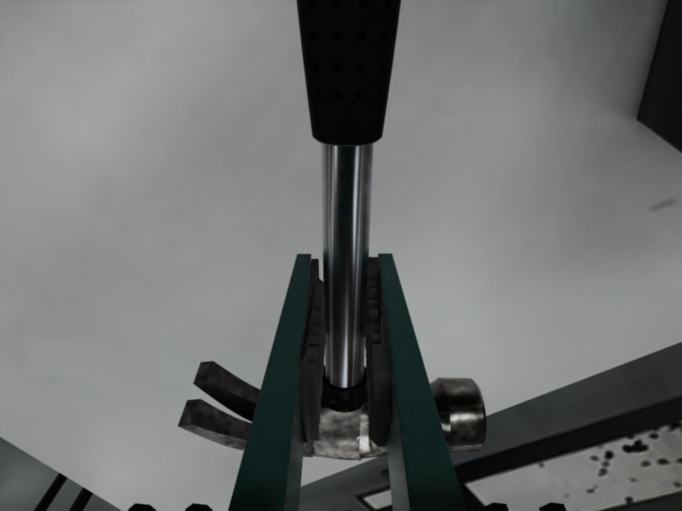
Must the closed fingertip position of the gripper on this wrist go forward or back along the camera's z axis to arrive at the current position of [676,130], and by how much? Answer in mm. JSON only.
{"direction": "forward", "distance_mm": 116}

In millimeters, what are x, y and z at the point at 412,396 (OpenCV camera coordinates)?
(14, 27, 84)

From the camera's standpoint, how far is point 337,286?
0.395 ft

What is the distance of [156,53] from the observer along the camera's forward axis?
30.6 centimetres

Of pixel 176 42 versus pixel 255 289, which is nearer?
pixel 176 42

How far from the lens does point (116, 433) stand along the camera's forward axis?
551 millimetres

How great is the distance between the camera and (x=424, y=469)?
72 millimetres

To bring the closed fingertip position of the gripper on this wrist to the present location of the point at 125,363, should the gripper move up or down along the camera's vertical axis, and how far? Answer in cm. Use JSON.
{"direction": "down", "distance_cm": 10.7}

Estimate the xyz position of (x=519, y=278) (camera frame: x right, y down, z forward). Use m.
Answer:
(0.150, 0.020, 0.372)

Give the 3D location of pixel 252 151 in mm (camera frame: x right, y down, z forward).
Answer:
(-67, -79, 337)

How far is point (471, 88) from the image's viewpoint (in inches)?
11.71

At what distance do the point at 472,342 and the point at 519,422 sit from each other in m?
1.351

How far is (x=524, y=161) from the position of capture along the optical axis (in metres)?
0.320

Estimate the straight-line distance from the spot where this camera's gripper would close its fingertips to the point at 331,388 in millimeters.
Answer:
33

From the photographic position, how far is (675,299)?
1.206ft

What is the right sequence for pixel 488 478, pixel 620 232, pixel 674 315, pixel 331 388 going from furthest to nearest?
1. pixel 488 478
2. pixel 674 315
3. pixel 620 232
4. pixel 331 388

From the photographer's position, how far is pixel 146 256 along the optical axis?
0.400m

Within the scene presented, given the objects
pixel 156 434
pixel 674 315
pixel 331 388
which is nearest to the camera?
pixel 331 388

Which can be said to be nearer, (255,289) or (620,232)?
(620,232)

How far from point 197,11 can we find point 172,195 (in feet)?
0.459

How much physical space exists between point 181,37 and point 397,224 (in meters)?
0.204

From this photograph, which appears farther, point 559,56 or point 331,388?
point 559,56

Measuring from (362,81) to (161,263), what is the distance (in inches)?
14.01

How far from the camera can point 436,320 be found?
1.330ft

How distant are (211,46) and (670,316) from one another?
0.421m

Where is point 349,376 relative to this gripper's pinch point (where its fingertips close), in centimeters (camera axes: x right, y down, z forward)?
(0.2, 2.7, 0.5)

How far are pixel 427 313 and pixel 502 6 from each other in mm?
244
